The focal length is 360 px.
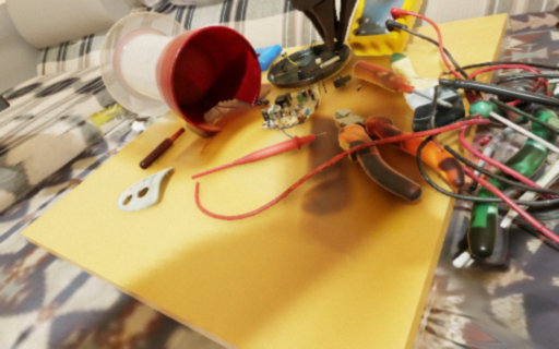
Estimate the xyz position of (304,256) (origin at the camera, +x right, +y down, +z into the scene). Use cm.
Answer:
(1.7, 5.7, 24.8)

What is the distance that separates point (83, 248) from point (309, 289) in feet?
0.81

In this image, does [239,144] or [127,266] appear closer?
[127,266]

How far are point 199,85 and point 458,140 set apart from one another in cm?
35.1

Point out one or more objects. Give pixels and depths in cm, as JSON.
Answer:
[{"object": "red test probe", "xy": [266, 151], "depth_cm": 35.5}, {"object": "brown circuit board", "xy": [292, 104], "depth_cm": 43.3}, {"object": "thin black rod", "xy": [537, 98], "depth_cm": 29.0}, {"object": "orange-red handled screwdriver", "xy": [379, 73], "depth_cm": 38.3}, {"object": "lantern", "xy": [146, 49], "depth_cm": 49.0}]

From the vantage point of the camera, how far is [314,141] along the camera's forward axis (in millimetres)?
358

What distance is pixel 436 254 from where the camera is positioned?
0.22 metres

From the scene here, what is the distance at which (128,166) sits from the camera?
46.4 centimetres

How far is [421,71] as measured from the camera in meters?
0.39

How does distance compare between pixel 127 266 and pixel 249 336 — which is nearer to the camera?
pixel 249 336

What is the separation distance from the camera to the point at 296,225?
0.27m

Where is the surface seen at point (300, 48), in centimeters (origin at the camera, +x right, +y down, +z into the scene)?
(3.5, -21.0, 59.5)

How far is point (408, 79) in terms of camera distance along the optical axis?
376 mm

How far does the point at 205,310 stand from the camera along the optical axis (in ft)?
0.79

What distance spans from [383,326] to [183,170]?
0.922 feet

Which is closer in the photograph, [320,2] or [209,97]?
[320,2]

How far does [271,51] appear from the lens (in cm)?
57.4

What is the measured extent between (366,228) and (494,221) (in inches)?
3.08
